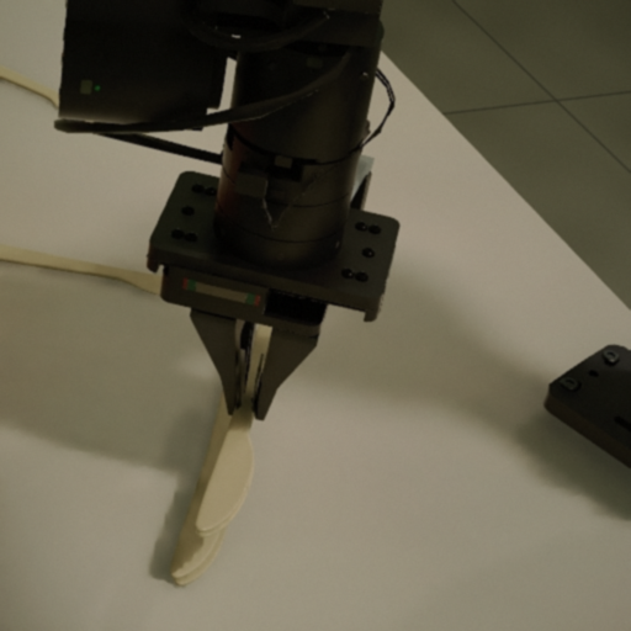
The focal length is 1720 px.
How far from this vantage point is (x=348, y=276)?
0.732m

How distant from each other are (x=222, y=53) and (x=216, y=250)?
0.314ft

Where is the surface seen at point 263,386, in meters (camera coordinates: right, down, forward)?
(-0.024, 0.032, 0.778)

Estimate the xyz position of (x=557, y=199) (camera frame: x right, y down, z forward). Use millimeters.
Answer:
(367, -176, 2609)

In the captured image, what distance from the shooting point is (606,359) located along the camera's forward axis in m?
0.917

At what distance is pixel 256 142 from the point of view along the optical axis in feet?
2.287

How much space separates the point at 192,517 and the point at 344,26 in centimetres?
25.4

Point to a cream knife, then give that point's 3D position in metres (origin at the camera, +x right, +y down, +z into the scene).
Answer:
[40, 258], at (-0.147, -0.031, 0.921)

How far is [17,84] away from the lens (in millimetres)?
1056

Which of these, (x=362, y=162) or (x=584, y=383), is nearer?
(x=362, y=162)

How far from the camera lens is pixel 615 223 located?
2.585m

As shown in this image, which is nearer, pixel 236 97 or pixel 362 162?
pixel 236 97

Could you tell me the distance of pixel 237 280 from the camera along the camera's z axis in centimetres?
72.9

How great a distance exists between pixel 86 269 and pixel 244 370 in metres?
0.172

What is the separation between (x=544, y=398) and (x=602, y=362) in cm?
4.3

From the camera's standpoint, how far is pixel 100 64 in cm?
66.4

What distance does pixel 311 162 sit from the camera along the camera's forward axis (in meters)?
0.700
